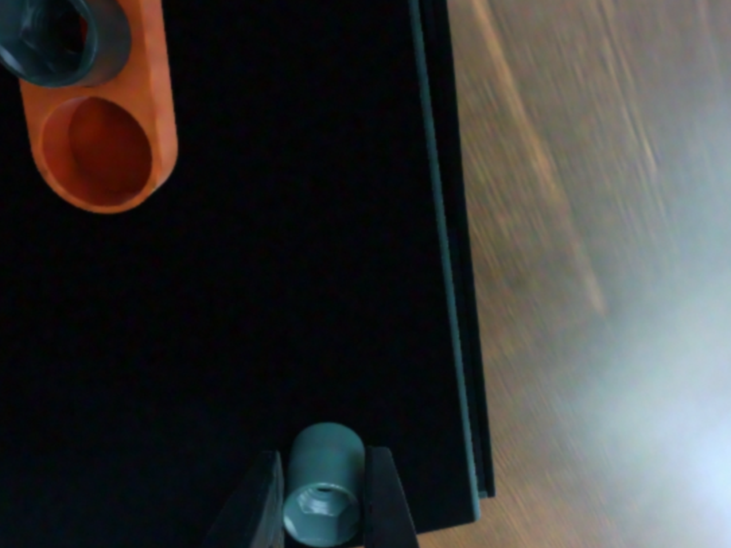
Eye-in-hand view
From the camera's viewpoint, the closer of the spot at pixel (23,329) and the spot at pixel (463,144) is the spot at pixel (23,329).
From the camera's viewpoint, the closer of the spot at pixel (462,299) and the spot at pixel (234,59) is the spot at pixel (234,59).
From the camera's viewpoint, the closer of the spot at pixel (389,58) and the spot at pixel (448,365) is the spot at pixel (389,58).
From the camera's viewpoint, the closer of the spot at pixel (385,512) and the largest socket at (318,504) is the spot at pixel (385,512).
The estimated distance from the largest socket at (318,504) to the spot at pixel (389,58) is 8.8 cm.
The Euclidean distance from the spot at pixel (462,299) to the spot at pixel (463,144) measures 8.4 cm.
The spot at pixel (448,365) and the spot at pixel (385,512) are 4.4 cm apart.
